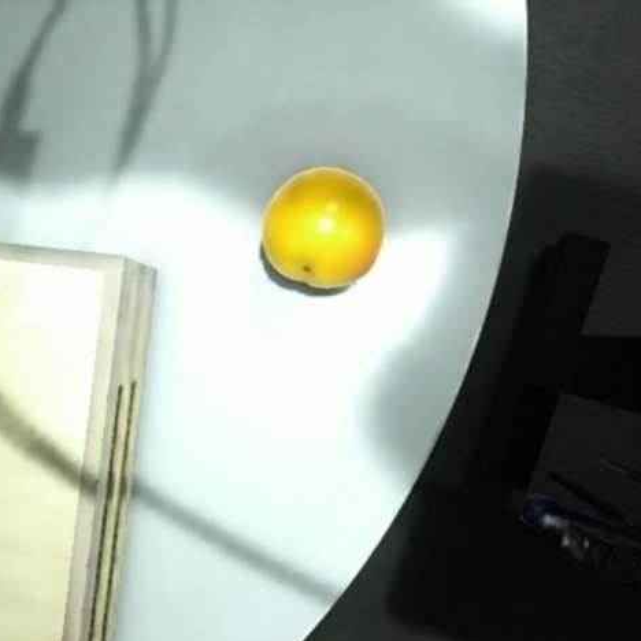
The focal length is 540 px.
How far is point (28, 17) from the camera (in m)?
0.320
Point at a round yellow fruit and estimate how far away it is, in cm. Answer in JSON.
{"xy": [310, 232], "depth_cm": 24.0}
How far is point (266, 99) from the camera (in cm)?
30.0
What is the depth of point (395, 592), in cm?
100.9
